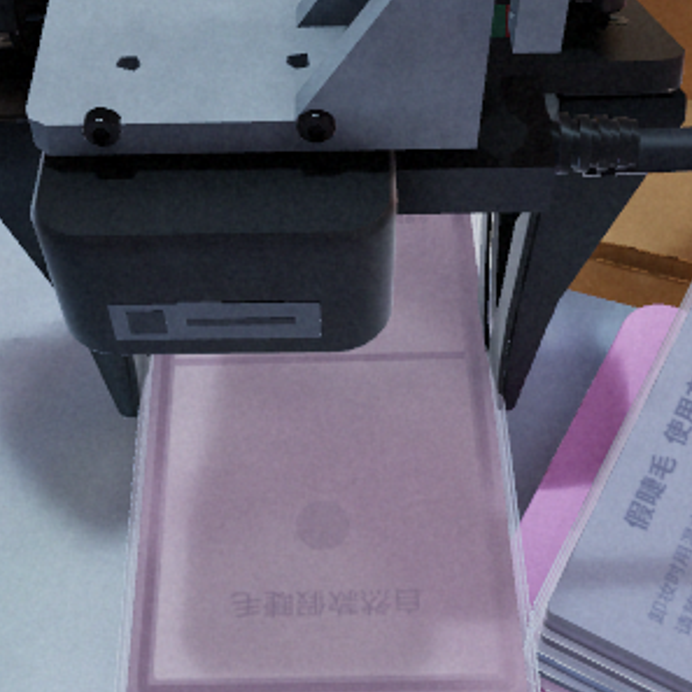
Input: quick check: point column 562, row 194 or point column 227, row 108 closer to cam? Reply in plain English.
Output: Looking at point column 562, row 194 and point column 227, row 108, the camera sits closer to point column 227, row 108.
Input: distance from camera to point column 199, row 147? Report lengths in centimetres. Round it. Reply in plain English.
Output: The estimated depth of point column 199, row 147 from the camera is 14 centimetres.
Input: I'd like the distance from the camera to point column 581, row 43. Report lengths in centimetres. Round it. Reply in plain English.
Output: The estimated depth of point column 581, row 43 from the camera is 21 centimetres.
